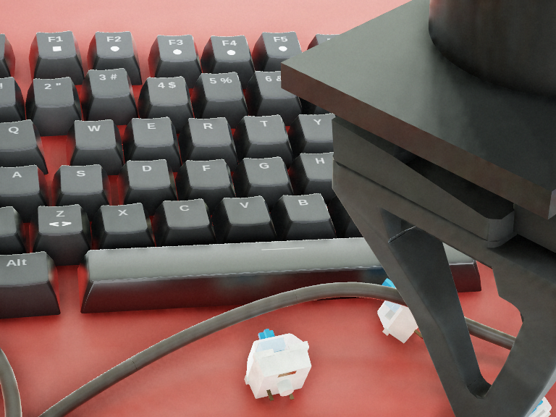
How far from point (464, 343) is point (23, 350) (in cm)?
12.1

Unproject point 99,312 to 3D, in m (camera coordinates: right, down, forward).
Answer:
(-0.050, 0.029, 0.347)

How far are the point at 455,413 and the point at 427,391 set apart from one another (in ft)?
0.11

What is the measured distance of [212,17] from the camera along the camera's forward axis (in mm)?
463

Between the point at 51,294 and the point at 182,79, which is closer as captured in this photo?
the point at 51,294

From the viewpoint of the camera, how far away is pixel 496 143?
0.22 meters

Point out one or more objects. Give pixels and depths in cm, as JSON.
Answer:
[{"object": "usb cable", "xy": [371, 289], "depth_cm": 33.5}]

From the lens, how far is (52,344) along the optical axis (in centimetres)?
33.8

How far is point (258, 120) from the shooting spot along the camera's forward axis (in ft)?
1.33

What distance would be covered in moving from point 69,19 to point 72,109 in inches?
2.58

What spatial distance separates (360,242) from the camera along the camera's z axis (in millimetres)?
366

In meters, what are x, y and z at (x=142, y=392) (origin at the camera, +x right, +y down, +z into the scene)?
(-0.036, 0.049, 0.329)

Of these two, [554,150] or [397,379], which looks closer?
[554,150]

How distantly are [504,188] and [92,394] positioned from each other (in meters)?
0.14

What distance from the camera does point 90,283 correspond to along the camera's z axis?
0.34m

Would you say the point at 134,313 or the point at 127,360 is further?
the point at 134,313

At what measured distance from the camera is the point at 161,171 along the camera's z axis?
1.251 ft

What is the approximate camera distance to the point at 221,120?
40.2cm
